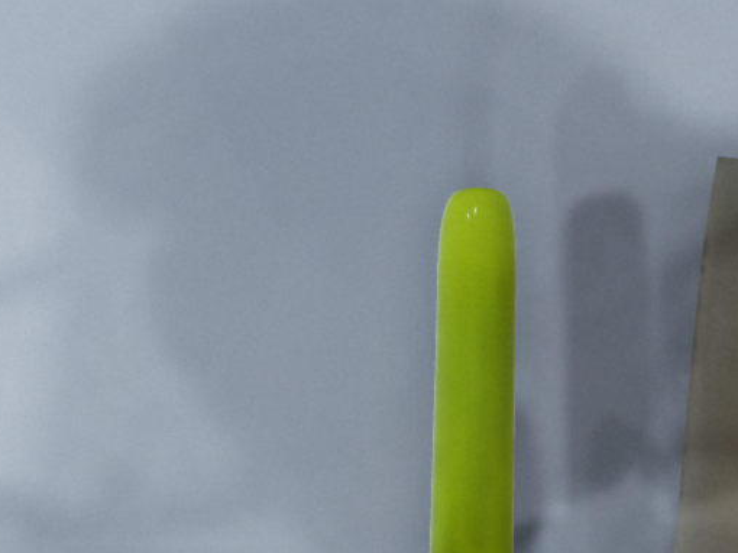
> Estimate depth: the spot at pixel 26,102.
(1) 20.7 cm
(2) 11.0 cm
(1) 20.7 cm
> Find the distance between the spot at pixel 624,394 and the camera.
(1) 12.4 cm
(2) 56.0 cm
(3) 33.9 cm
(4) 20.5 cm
(4) 20.5 cm
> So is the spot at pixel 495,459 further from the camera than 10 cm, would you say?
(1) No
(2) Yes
(2) Yes
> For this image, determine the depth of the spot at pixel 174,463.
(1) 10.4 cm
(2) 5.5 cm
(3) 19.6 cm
(3) 19.6 cm
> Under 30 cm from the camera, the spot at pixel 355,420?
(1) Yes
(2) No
(1) Yes
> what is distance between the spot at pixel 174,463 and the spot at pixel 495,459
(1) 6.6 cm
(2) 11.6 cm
(1) 6.6 cm
